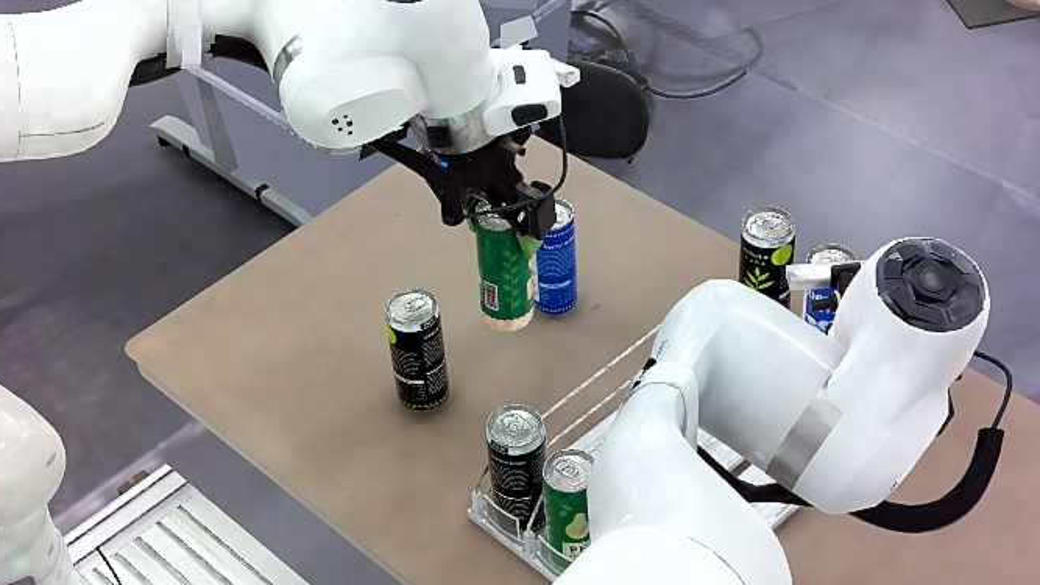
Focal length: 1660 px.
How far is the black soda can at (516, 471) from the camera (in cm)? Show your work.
Actual size ≈ 11.4 cm
Edges: (516, 404), (516, 517)
Size in the image = 517 − 404 = 113 px
Depth = focal length × actual size / size in the image = 1660 × 11.4 / 113 = 167.5 cm
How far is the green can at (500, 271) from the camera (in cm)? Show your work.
Actual size ≈ 5.2 cm
Edges: (479, 273), (533, 270)
Size in the image = √((533 − 479)² + (273 − 270)²) = 54 px
Depth = focal length × actual size / size in the image = 1660 × 5.2 / 54 = 159.9 cm
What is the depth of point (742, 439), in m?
1.055
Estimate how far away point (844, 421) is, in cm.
102.2
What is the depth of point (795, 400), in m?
1.031
